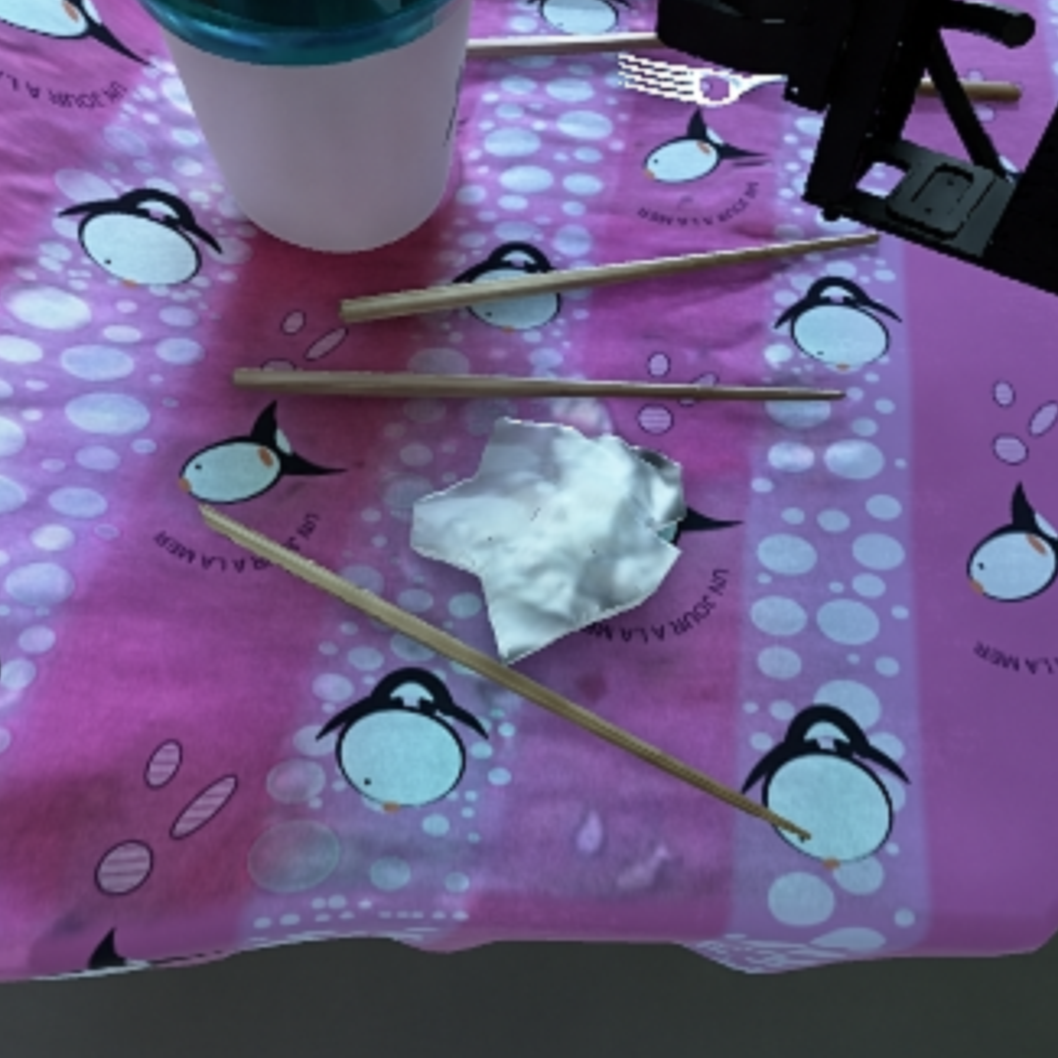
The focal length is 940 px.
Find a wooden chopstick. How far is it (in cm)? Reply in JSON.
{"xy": [444, 646], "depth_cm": 31.4}
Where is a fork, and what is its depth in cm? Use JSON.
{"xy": [747, 86], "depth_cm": 46.3}
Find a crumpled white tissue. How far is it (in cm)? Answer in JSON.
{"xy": [597, 545], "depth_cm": 32.2}
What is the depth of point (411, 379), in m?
0.362
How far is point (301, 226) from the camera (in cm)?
37.6
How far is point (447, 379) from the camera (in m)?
0.363
